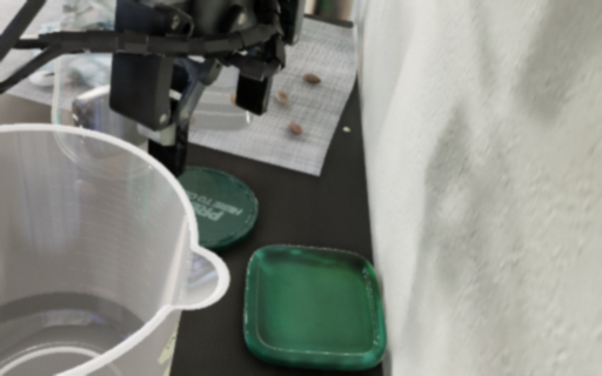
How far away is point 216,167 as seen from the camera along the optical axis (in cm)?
45.3

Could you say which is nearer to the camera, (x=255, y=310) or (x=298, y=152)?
(x=255, y=310)

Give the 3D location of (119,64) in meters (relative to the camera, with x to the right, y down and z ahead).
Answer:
(-0.083, -0.057, 0.262)

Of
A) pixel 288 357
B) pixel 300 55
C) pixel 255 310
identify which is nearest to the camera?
pixel 288 357

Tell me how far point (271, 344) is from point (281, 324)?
0.016 m

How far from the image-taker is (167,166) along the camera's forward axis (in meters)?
0.318

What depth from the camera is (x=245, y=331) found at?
327 mm

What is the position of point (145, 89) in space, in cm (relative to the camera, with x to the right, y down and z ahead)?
(-7.1, -4.5, 26.1)

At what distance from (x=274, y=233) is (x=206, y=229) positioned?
49mm

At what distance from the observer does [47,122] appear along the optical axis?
0.463m

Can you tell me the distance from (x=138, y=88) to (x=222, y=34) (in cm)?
4.8

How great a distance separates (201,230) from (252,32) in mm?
168

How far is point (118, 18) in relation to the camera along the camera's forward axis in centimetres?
25.2

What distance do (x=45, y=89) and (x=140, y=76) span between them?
0.287 meters

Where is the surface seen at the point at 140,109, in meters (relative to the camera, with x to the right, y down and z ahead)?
(-0.075, -0.037, 0.267)

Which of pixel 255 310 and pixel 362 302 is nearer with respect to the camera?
pixel 255 310

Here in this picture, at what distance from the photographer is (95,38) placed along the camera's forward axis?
0.759ft

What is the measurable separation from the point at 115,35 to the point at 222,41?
0.044 meters

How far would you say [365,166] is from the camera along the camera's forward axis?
0.489 metres

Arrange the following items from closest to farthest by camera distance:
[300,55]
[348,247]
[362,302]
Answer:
[362,302], [348,247], [300,55]

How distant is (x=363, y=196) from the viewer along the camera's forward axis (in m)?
0.454

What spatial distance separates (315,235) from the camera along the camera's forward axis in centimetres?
40.9

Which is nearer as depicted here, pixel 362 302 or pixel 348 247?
pixel 362 302
